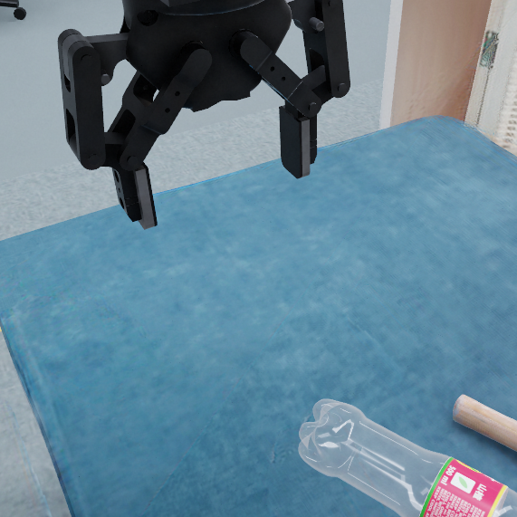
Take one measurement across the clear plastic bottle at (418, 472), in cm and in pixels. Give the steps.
Actual size: about 5.5 cm
Edges: (397, 514), (430, 450)
Size in the image = sqrt((430 - 397)^2 + (514 - 450)^2) = 72 px
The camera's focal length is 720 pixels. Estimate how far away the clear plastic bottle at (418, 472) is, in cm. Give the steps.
Depth = focal length * actual size / size in the image = 720 * 5.5 / 72 = 55.0 cm
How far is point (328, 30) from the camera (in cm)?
36.0
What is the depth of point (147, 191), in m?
0.359
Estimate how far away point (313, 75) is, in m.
0.388
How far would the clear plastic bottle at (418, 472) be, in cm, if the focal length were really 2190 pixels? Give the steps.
Depth = focal length * actual size / size in the image = 2190 * 5.5 / 72 = 167.3 cm
